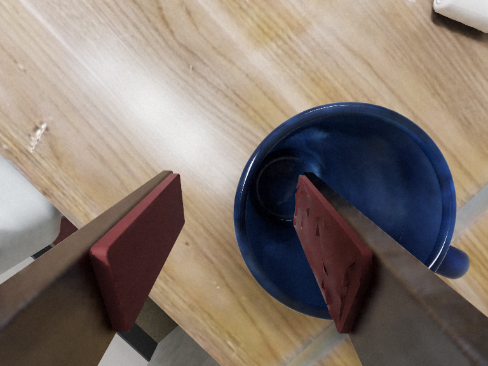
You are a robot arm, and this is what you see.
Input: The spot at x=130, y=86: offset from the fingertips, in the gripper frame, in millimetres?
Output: left 95, up 49, forward 119
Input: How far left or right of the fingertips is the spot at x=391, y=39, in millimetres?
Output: right 127
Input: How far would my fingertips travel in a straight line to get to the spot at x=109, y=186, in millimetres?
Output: 155
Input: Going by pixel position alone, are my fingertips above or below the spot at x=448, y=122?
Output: below
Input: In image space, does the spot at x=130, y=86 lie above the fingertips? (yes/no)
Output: yes
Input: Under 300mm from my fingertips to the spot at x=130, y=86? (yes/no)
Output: yes
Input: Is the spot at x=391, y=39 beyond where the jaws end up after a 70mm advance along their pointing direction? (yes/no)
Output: yes
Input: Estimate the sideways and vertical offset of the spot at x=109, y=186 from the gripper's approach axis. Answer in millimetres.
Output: left 117, down 33
